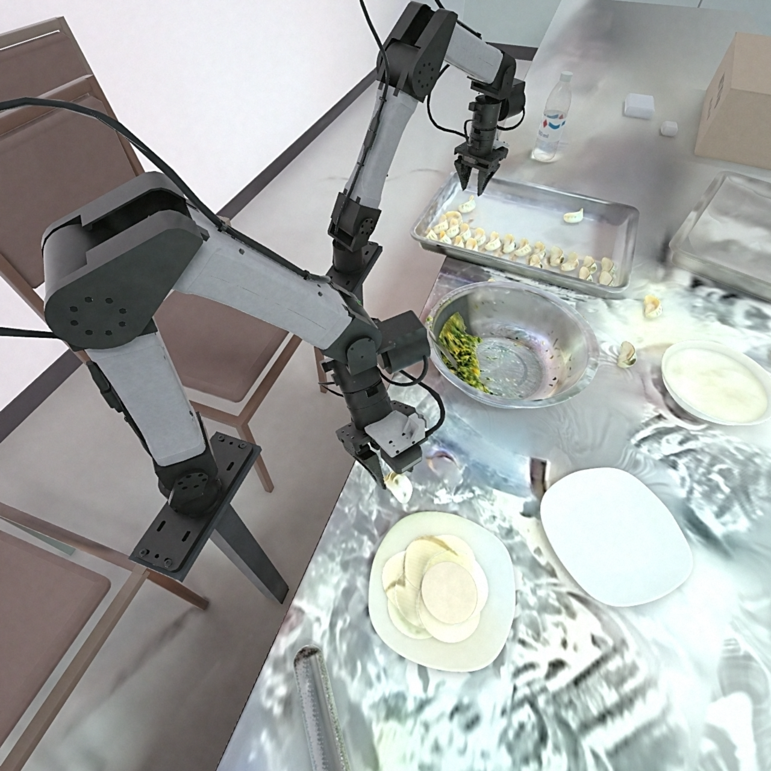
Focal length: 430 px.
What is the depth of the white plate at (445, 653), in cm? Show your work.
Physical size: about 18.7 cm
Edges: (370, 573), (514, 609)
Size in pixels = sqrt((514 - 370)^2 + (609 - 573)^2) = 148 px
Depth = focal length * physical size / size in pixels = 430 * 18.7 / 148 = 54.3 cm
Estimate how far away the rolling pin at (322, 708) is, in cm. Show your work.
Physical size: about 3.6 cm
Edges: (302, 714), (335, 706)
Size in pixels = sqrt((335 - 302)^2 + (714 - 706)^2) = 34 px
Depth = focal length * physical size / size in pixels = 430 * 3.6 / 34 = 45.5 cm
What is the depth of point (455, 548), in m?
0.598
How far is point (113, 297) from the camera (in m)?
0.310
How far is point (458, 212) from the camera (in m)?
1.064
